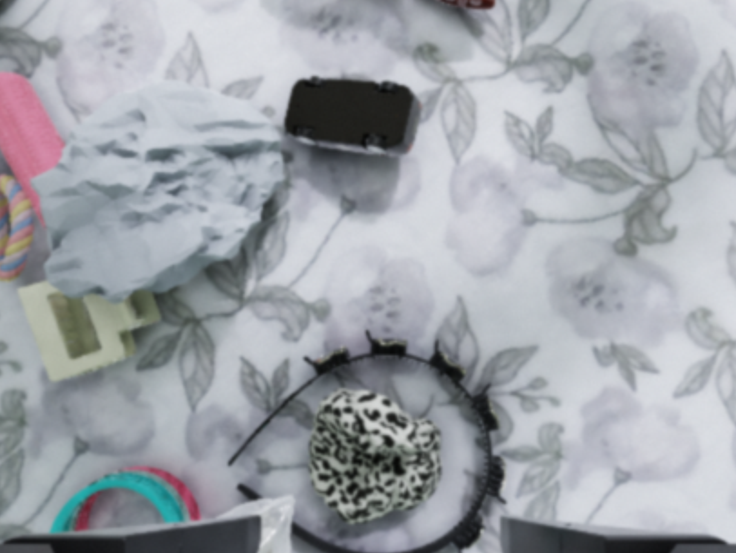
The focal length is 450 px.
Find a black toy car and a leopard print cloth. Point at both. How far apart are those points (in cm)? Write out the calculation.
Black toy car: pixel (385, 107), depth ≈ 22.0 cm
Leopard print cloth: pixel (390, 454), depth ≈ 21.8 cm
Difference in the image plane ≈ 16.9 cm
Depth difference = 22.0 − 21.8 = 0.2 cm
Total distance = √(difference in the image plane² + depth difference²) = √(16.9² + 0.2²) = 16.9 cm
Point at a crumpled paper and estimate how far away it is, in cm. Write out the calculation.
Pixel: (149, 187)
Edge pixels: (132, 90), (182, 284)
Apparent size = √((182 − 132)² + (284 − 90)²) = 200 px
True size ≈ 9.3 cm
Depth = focal length × true size ÷ apparent size = 450 × 9.3 ÷ 200 = 20.9 cm
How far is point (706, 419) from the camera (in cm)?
24.8
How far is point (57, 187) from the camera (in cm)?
18.9
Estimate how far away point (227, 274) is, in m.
0.253
